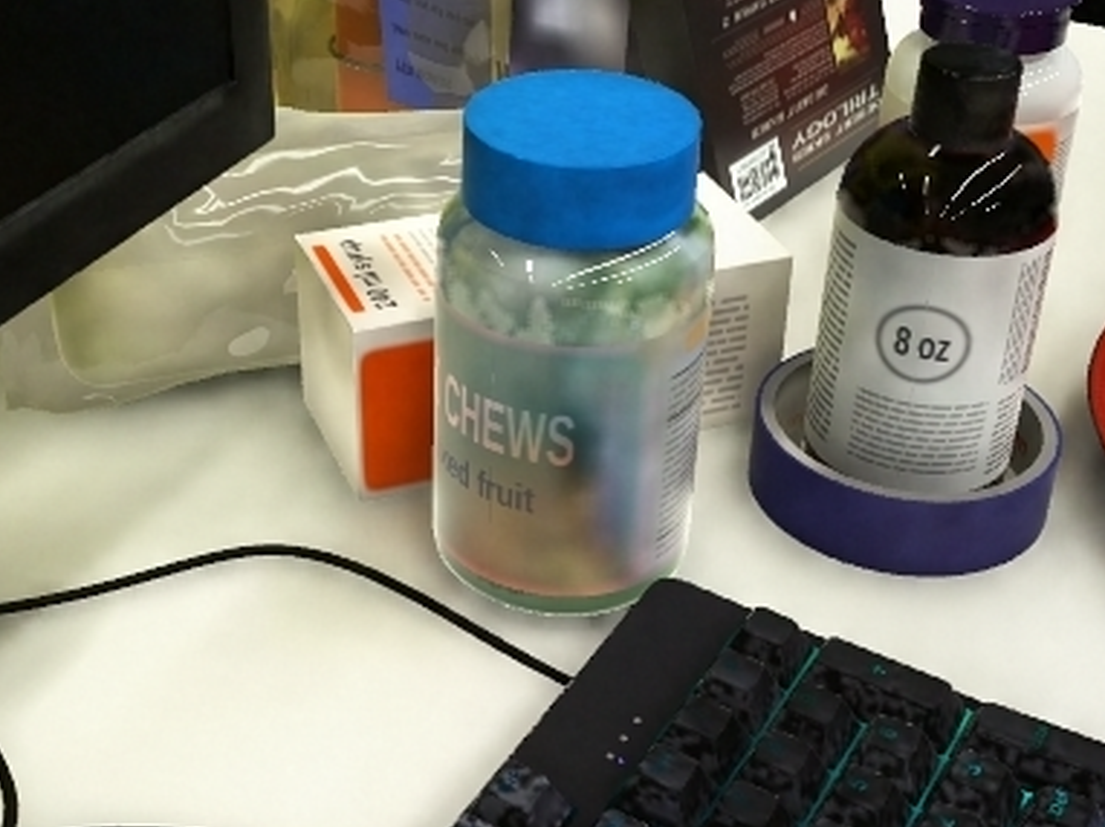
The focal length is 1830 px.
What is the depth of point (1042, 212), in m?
0.479
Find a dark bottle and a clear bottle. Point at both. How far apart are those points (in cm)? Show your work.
Dark bottle: at (927, 224), depth ~ 47.6 cm
Clear bottle: at (539, 432), depth ~ 46.1 cm
Offset across the image ~ 11.5 cm
Depth offset = 47.6 - 46.1 = 1.5 cm
Total distance = sqrt(offset across the image**2 + depth offset**2) = sqrt(11.5**2 + 1.5**2) = 11.6 cm
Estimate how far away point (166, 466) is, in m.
0.557
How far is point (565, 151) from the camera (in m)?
0.437
